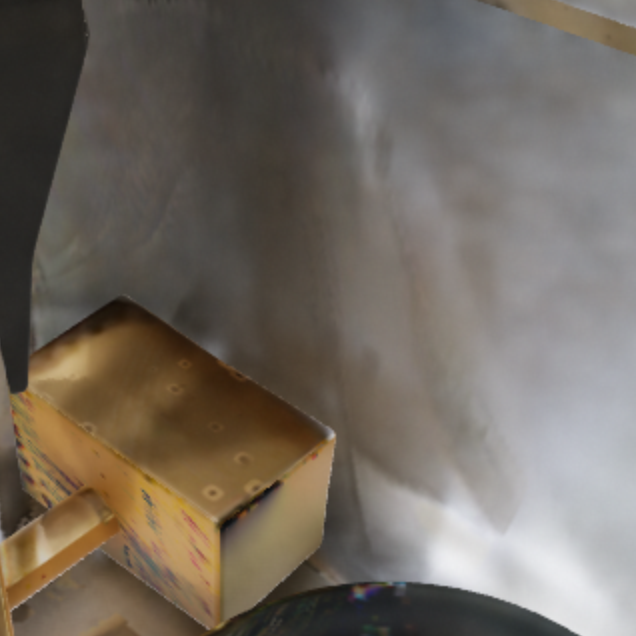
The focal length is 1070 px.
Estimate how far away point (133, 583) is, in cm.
27.0
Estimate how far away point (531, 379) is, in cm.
25.1
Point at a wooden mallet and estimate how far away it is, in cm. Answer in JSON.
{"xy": [219, 453], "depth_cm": 24.3}
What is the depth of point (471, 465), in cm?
27.4
